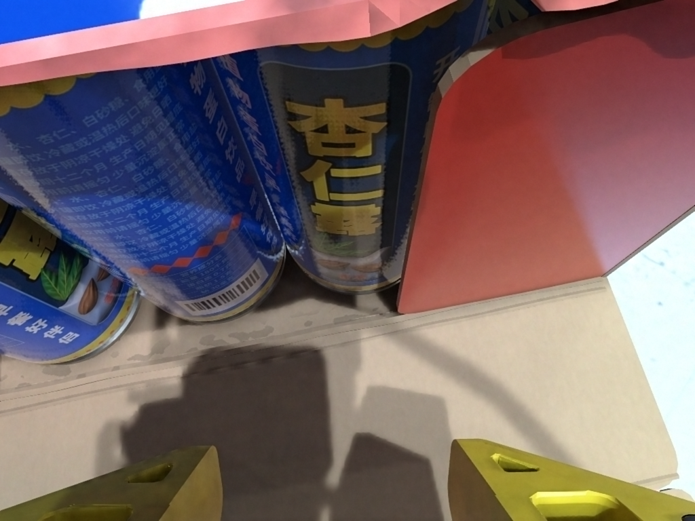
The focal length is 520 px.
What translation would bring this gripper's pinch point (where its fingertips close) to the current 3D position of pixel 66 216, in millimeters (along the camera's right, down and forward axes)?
(-49, -45, 3)

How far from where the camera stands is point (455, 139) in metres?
0.076

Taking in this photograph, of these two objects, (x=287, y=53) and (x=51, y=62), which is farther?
(x=287, y=53)

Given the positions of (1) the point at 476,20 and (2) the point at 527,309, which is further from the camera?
(2) the point at 527,309

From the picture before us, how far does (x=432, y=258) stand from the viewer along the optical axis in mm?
124

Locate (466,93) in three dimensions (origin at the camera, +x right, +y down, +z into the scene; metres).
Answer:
(0.015, -0.021, 0.067)

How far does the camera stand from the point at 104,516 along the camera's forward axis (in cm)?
6.8

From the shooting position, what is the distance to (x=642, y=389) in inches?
6.48

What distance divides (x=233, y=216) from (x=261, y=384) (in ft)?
0.224

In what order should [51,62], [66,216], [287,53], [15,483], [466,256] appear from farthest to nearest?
[15,483] → [466,256] → [66,216] → [287,53] → [51,62]

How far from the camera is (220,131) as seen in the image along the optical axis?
0.340 feet

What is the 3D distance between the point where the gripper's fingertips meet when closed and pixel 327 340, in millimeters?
83

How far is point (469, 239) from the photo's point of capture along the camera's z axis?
0.384ft

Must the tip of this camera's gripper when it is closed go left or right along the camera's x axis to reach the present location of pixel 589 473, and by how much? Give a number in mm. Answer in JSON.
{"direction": "right", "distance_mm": 36}

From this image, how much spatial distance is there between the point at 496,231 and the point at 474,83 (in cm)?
5.6

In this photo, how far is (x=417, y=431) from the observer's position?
16.3 cm

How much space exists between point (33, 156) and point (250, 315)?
0.108 meters

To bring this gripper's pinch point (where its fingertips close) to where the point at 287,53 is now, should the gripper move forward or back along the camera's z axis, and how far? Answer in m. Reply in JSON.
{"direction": "back", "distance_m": 0.021}

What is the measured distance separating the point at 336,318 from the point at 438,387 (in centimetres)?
4.0

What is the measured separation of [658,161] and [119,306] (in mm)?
152

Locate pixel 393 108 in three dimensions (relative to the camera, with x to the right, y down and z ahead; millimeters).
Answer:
(7, -24, 83)

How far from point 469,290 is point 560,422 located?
5.1 centimetres

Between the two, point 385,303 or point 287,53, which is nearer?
point 287,53

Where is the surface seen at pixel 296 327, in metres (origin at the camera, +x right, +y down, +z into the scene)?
(-0.017, 0.023, 0.176)

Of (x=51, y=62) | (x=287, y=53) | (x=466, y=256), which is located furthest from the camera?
(x=466, y=256)

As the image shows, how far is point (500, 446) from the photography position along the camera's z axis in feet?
0.275

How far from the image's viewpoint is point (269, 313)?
0.179m
